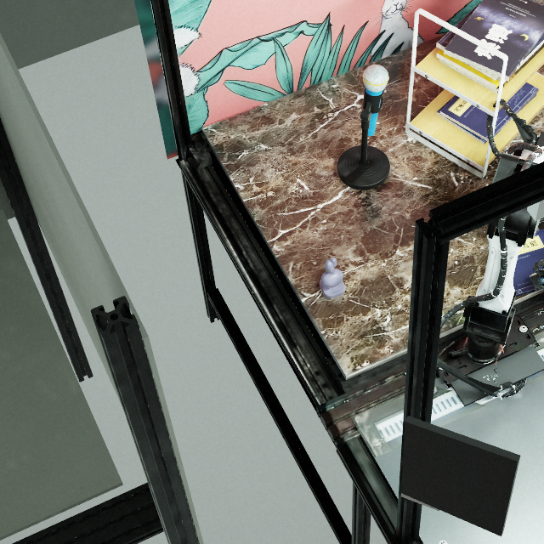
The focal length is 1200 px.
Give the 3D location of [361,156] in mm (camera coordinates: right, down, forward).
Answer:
(189, -243, 2527)

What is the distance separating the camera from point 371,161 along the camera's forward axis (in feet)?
8.368

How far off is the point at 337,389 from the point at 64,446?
53.5 centimetres

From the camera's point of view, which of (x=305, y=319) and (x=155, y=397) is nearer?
(x=155, y=397)

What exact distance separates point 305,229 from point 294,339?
0.795 ft

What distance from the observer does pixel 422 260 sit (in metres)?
1.375

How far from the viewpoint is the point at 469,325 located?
2.239 m

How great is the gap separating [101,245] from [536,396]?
116.0cm

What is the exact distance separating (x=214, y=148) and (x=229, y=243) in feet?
0.750

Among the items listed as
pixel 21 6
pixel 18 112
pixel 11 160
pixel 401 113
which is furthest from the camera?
pixel 21 6

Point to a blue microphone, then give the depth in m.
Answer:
(375, 72), 2.373 m

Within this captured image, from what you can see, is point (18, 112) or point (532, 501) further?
point (532, 501)

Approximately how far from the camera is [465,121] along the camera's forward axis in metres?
2.558

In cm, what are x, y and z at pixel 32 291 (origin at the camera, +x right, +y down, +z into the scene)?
(-48.6, 3.9, 243.8)

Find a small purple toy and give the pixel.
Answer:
(331,287)

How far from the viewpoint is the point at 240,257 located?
2530mm

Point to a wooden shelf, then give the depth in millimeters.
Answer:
(437, 71), 2436 millimeters

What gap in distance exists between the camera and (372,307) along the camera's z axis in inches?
93.56

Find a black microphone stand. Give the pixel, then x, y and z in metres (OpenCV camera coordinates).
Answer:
[361, 164], at (0.190, -0.228, 2.542)

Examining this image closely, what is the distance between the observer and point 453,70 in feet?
7.992

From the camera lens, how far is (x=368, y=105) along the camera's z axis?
2.422 m
